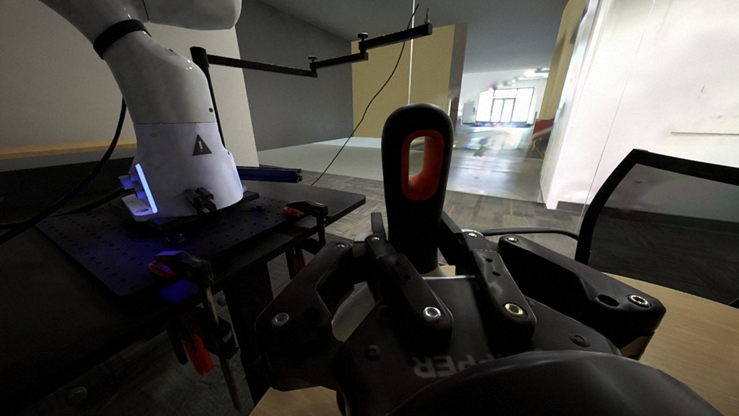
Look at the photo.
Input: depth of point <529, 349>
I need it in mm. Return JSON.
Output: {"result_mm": 68}
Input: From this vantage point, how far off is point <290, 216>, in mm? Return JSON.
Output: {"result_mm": 453}
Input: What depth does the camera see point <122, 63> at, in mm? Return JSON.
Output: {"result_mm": 315}
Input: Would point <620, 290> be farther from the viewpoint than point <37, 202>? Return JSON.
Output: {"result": false}
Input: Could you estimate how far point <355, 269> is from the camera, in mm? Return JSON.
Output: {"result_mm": 121}
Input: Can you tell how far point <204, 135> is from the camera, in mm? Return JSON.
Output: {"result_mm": 384}
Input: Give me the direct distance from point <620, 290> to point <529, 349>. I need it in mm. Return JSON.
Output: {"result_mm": 49}
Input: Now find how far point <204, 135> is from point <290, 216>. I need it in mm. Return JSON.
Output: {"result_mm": 189}
